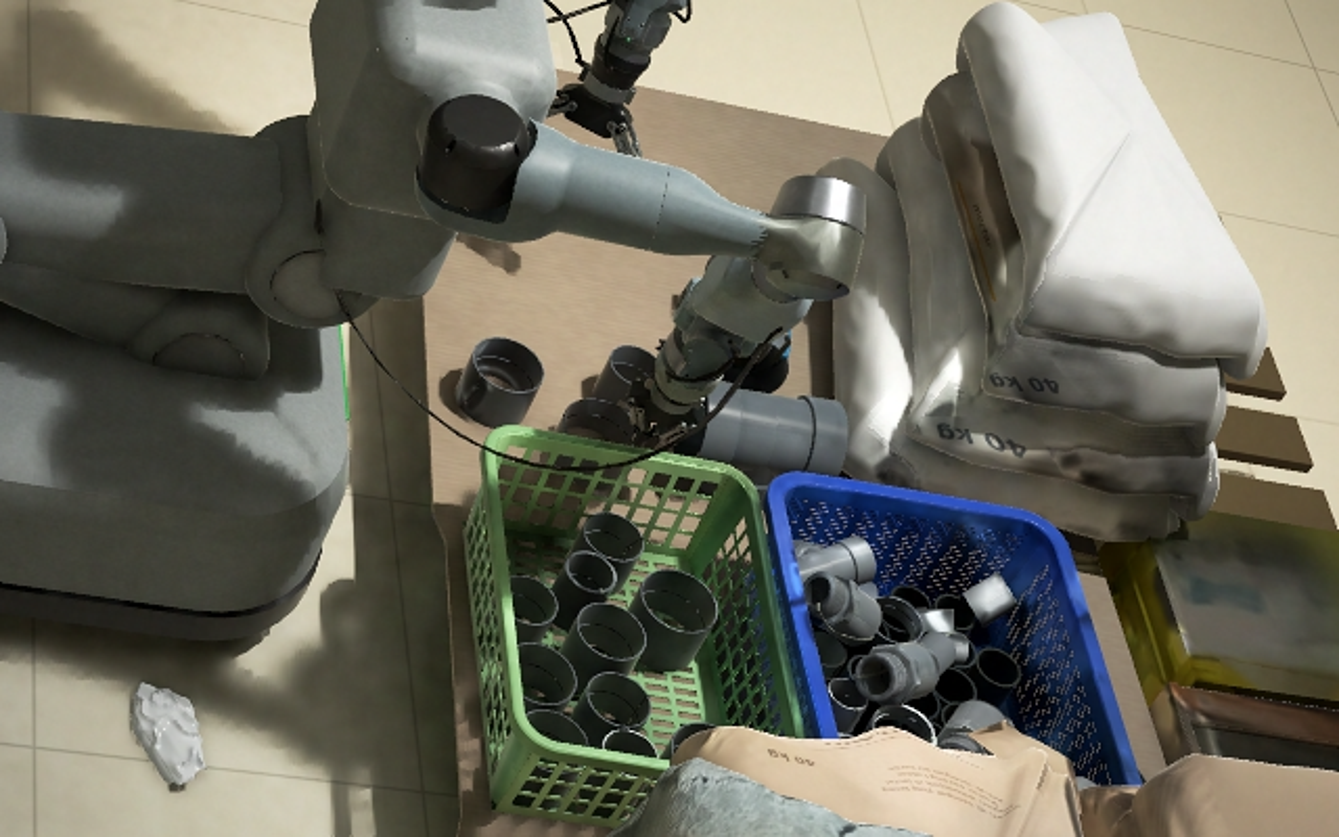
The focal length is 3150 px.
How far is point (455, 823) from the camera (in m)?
3.478
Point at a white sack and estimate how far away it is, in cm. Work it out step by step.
Pixel: (1055, 128)
Edges: (984, 6), (1164, 353)
Size in pixels = √((1164 − 984)² + (353 − 6)²) = 391 px
Real size ≈ 49.5 cm
Depth = focal length × real size / size in pixels = 3150 × 49.5 / 391 = 398.8 cm
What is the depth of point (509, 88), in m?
3.132
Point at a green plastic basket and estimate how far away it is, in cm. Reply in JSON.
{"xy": [517, 748], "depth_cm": 325.0}
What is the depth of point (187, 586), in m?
3.397
